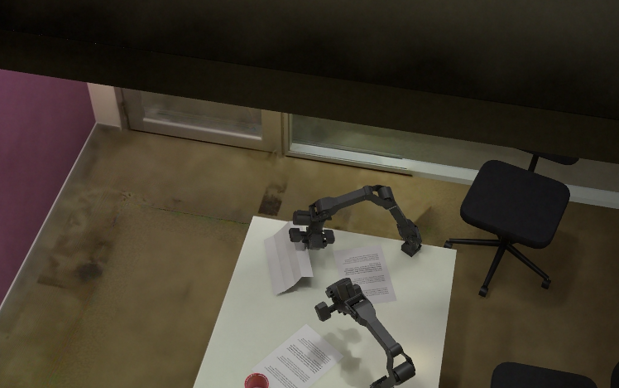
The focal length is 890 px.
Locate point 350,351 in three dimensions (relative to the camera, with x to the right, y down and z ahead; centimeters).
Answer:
(16.0, 61.3, 349.2)

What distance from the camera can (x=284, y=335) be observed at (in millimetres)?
3538

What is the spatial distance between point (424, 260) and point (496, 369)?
1.767 ft

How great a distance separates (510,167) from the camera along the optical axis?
4.506m

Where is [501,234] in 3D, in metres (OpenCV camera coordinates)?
(0.916, 0.191, 4.256)

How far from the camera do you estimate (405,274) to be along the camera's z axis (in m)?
3.744

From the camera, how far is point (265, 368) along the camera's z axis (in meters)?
3.435

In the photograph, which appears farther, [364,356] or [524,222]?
[524,222]

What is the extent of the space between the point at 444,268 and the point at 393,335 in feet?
1.343

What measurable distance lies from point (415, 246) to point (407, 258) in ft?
0.212

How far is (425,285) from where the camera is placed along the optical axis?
370.5cm

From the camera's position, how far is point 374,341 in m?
3.523

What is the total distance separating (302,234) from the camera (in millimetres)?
3627

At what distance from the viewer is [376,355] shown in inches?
137.02

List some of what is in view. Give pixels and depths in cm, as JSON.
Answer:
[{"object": "white printed sheet", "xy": [302, 352], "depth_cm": 348.4}]

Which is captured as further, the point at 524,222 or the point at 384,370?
the point at 524,222

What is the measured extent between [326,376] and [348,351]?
14.5cm

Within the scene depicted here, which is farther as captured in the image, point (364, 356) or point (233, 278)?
point (233, 278)
